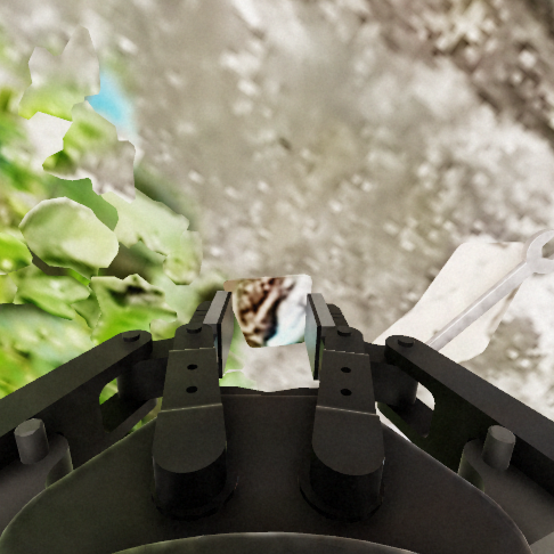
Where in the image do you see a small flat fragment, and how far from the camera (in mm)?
[258,318], 153 mm

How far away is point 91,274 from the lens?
159mm

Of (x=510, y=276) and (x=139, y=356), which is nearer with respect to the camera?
(x=139, y=356)

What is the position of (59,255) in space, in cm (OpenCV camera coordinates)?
(-9.8, -0.9, 15.5)

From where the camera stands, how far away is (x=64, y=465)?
7.3 cm

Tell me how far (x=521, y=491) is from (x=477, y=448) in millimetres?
11

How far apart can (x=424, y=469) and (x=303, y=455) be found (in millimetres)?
22

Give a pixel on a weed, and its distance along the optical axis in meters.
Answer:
[82, 243], 0.152 meters

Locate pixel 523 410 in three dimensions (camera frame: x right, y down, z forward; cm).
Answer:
(5.6, 3.1, 8.0)

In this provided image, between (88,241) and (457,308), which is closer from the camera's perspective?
(88,241)

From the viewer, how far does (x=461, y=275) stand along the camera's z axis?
0.183m

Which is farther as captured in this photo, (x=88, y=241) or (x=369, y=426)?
(x=88, y=241)

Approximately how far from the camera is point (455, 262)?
7.14 inches

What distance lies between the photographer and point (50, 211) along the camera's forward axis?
145mm

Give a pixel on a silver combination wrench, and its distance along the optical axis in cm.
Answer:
(534, 266), 17.6 cm

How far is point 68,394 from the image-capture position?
81 mm

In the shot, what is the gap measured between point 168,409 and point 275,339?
92 mm

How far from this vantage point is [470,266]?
182 mm

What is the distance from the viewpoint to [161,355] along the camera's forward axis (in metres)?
0.107

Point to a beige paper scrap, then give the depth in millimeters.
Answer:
(461, 274), 183 millimeters

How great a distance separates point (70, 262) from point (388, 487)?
15.4 centimetres
